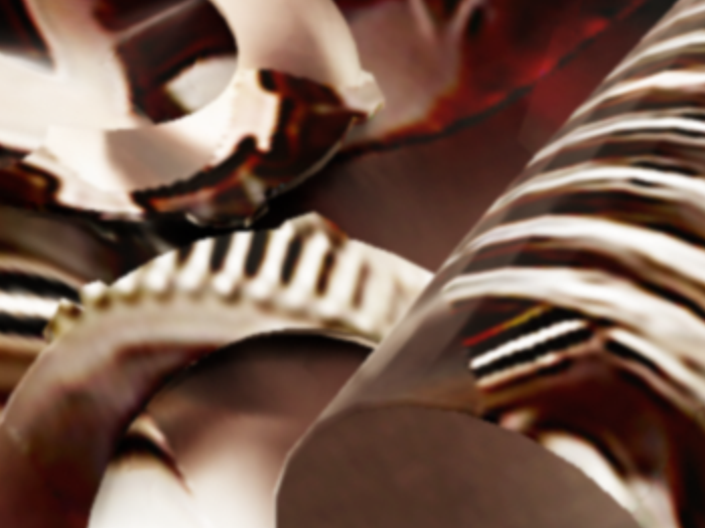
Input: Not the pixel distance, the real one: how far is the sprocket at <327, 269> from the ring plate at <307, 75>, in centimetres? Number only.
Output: 4.1
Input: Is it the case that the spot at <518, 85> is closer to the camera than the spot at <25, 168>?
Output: no
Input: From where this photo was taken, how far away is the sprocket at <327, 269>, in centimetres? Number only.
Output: 30.8
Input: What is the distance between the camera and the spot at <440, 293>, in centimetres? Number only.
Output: 26.7
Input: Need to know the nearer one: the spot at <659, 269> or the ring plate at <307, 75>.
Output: spot at <659, 269>
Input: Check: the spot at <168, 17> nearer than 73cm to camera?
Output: yes
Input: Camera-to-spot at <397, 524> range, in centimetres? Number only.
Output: 25.5
